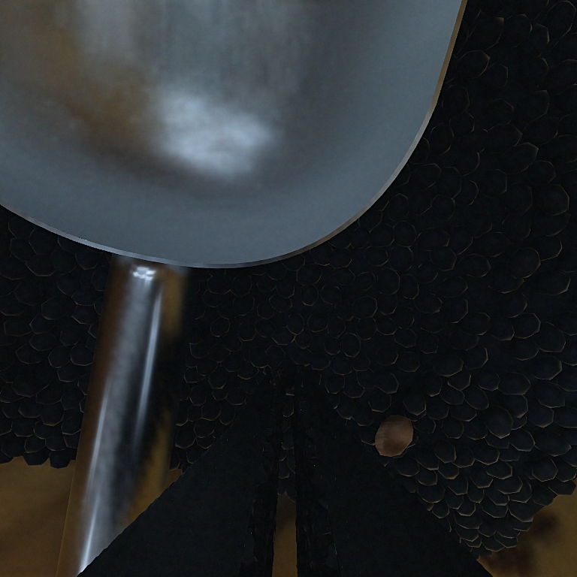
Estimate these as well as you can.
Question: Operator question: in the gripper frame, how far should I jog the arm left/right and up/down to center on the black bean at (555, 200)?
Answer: 74 millimetres to the right; 56 millimetres up

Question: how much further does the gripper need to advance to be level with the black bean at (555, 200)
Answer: Approximately 13 millimetres

